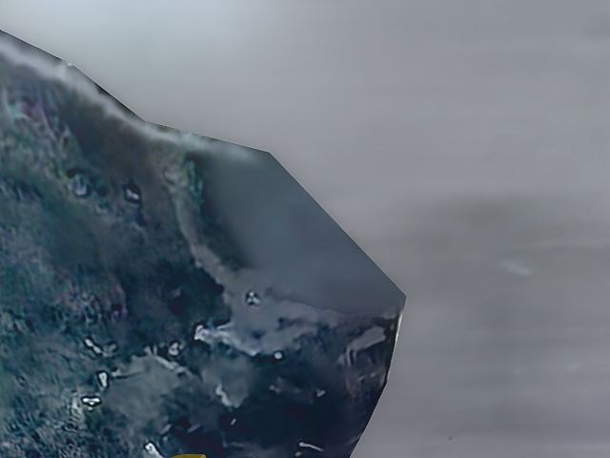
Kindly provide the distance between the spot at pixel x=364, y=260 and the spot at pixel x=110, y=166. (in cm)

9.0 cm

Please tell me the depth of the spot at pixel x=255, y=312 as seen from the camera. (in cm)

14.2 cm

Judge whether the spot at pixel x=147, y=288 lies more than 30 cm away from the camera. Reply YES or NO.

NO

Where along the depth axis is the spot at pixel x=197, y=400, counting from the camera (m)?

0.152 m

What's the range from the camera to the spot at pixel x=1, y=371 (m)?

0.147 m

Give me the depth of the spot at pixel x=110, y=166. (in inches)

5.0 in

